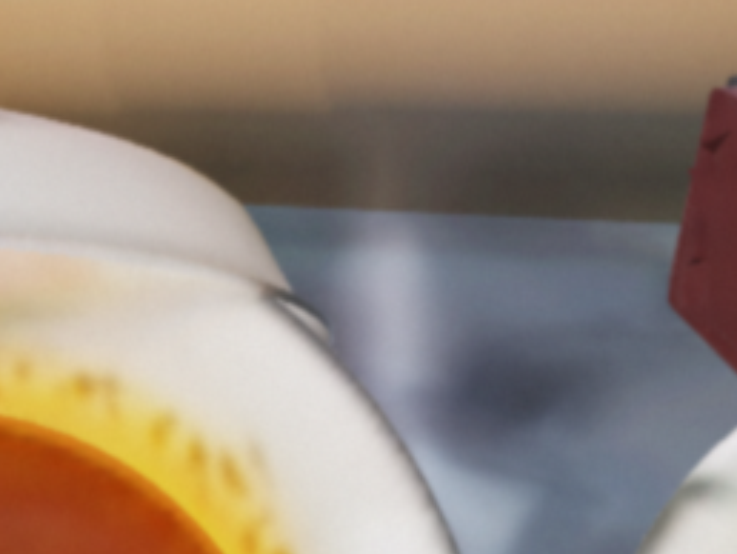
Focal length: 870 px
In this image, the depth of point (4, 364) is roughly 191 mm.
The distance from the camera to point (689, 501) comes out to 131 mm.
Measured point to point, point (112, 309) and point (689, 501) are 106 mm apart.
The distance from the camera to point (112, 309) is 174 mm.
In camera coordinates, point (229, 372) has a depth of 159 mm.
